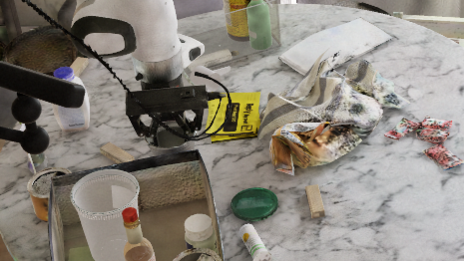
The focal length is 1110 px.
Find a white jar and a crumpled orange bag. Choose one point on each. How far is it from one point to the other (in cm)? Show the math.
White jar: at (213, 240), depth ≈ 188.2 cm
Crumpled orange bag: at (332, 144), depth ≈ 214.2 cm
Offset across the image ≈ 25.4 cm
Depth offset = 214.2 − 188.2 = 26.0 cm
Total distance = √(offset across the image² + depth offset²) = √(25.4² + 26.0²) = 36.3 cm
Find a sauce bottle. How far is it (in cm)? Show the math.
Location: (136, 243)
Edges: (123, 248), (150, 243)
Size in pixels = √((150 − 123)² + (248 − 243)²) = 27 px
True size ≈ 4.3 cm
Depth = focal length × true size / size in pixels = 1110 × 4.3 / 27 = 176.8 cm
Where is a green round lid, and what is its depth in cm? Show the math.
Location: (241, 206)
Edges: (230, 204), (278, 204)
Size in pixels = 278 − 230 = 48 px
True size ≈ 8.8 cm
Depth = focal length × true size / size in pixels = 1110 × 8.8 / 48 = 203.5 cm
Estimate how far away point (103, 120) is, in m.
2.302
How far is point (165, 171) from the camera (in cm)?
202.2
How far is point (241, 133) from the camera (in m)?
2.224
